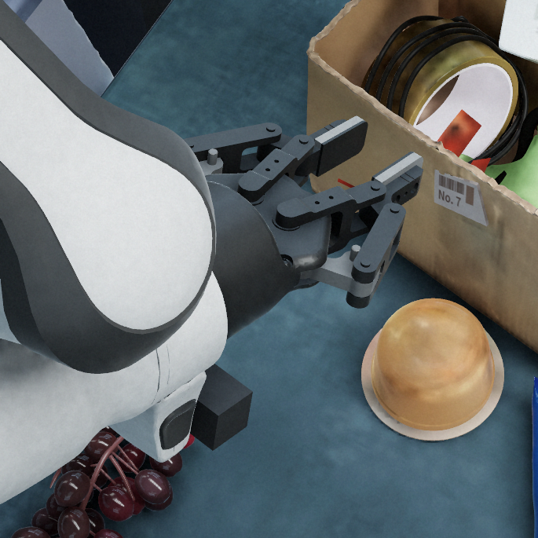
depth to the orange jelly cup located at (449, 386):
107.9 centimetres.
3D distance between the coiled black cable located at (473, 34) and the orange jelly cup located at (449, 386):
21.8 centimetres.
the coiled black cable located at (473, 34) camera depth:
113.3 centimetres.
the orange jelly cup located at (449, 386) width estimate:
8.5 centimetres.
